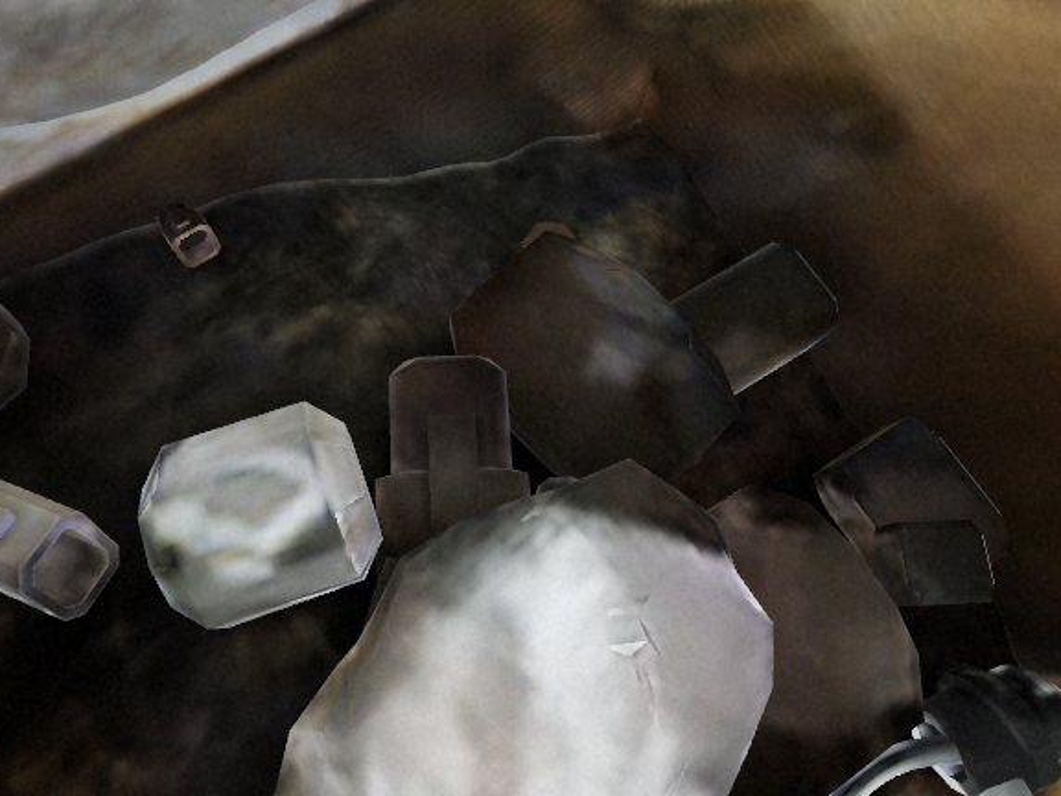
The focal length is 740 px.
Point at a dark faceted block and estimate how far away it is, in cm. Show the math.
Location: (592, 316)
Opposite edges: (500, 269), (686, 468)
Apparent size = sqrt((686 - 500)^2 + (468 - 269)^2) = 272 px
Physical size: about 5.5 cm
Distance from the camera = focal length * physical size / apparent size = 740 * 5.5 / 272 = 15.0 cm
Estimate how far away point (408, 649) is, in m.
0.109
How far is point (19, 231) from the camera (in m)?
0.162
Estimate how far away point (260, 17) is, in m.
0.146
